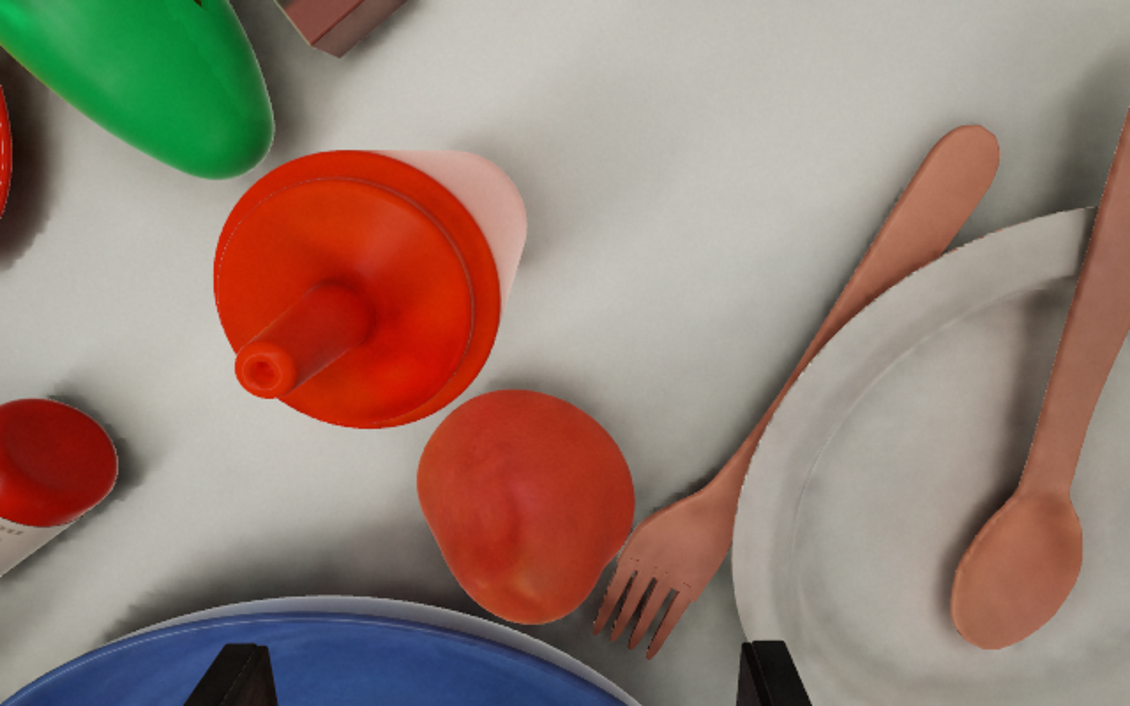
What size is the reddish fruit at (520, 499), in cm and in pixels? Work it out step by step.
Physical size ≈ 5.1 cm
Opposite edges: (429, 437), (609, 561)
Size in the image = √((609 - 429)² + (561 - 437)²) = 219 px
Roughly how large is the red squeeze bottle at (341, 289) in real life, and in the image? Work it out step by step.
Physical size ≈ 3.4 cm
Opposite edges: (214, 289), (510, 289)
Size in the image = 510 - 214 = 296 px
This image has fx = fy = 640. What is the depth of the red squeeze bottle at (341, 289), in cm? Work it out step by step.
Distance = focal length × physical size / size in the image = 640 × 3.4 / 296 = 7.4 cm
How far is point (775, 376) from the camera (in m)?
0.178
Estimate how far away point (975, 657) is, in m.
0.206
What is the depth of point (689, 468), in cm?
18.7
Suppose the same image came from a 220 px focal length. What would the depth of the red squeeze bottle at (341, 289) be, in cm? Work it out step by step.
Distance = focal length × physical size / size in the image = 220 × 3.4 / 296 = 2.5 cm
